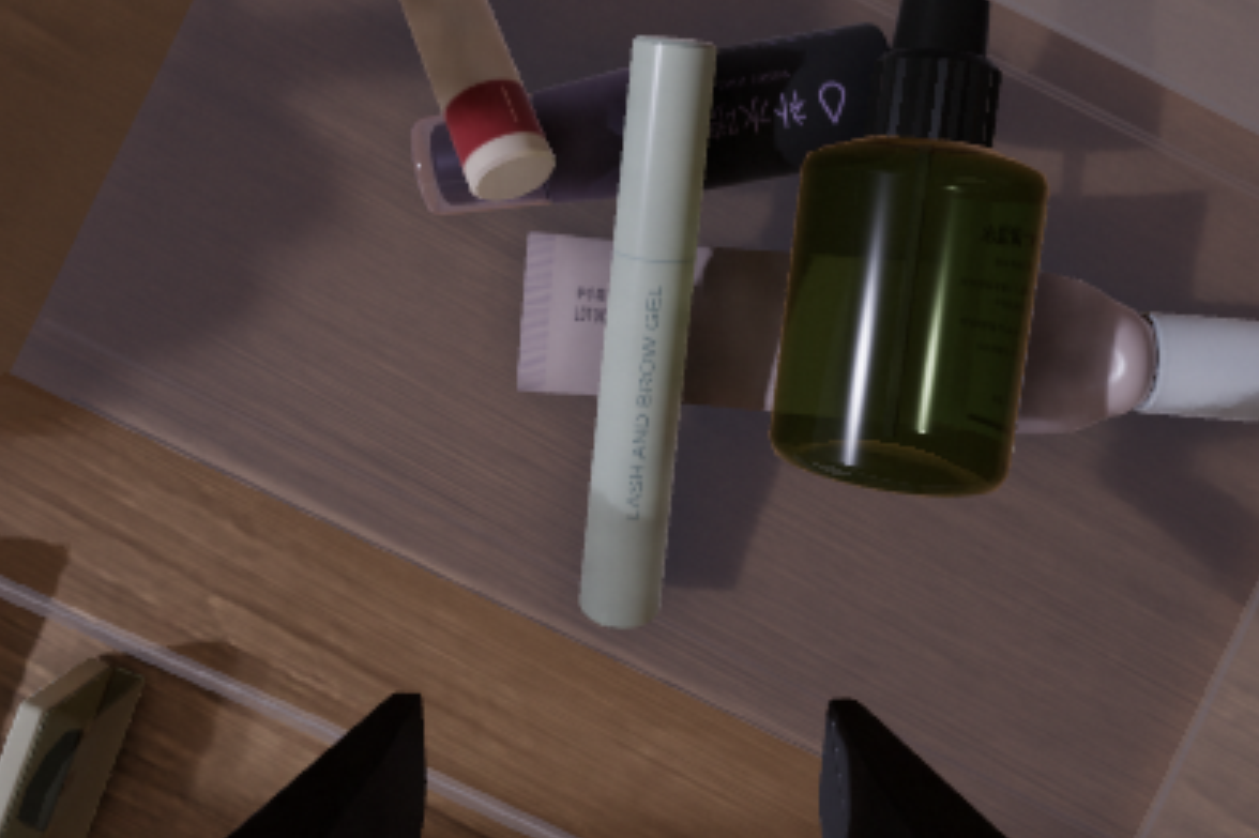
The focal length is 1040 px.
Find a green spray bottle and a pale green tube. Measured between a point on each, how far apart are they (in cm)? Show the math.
Green spray bottle: at (949, 242), depth ≈ 16.3 cm
Pale green tube: at (663, 174), depth ≈ 17.7 cm
Offset in the image plane ≈ 4.6 cm
Depth offset = 17.7 - 16.3 = 1.4 cm
Distance = √(offset in the image plane² + depth offset²) = √(4.6² + 1.4²) = 4.8 cm
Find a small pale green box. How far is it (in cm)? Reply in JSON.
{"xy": [59, 801], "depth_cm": 19.4}
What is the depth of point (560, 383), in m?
0.214
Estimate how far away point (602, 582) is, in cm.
19.9
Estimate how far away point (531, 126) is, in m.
0.179
